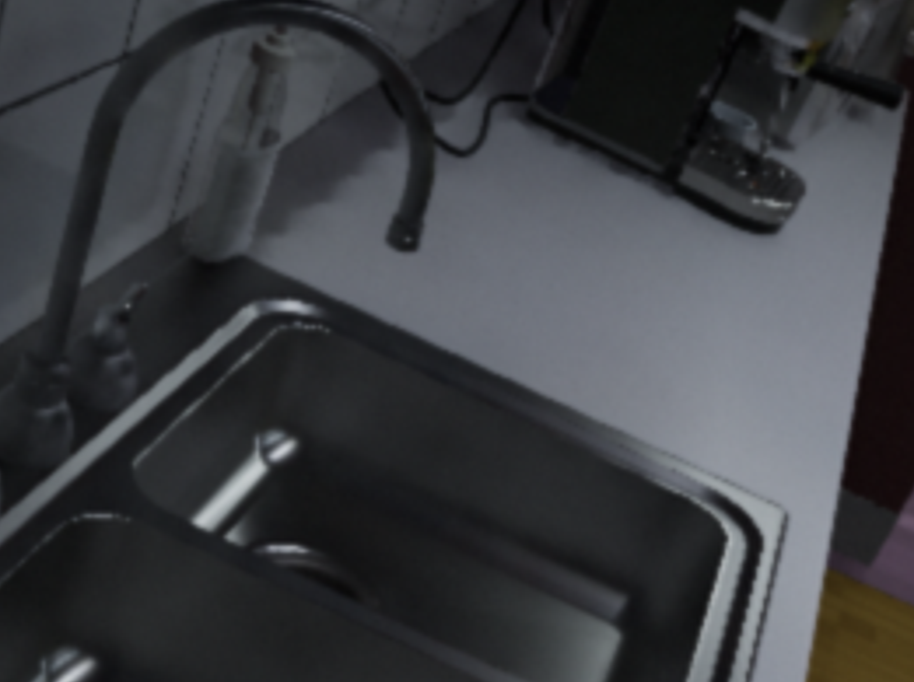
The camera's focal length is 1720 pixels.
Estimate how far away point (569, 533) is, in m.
1.48
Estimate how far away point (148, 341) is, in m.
1.31
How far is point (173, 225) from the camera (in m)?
1.49
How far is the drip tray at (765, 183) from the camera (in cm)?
205.0
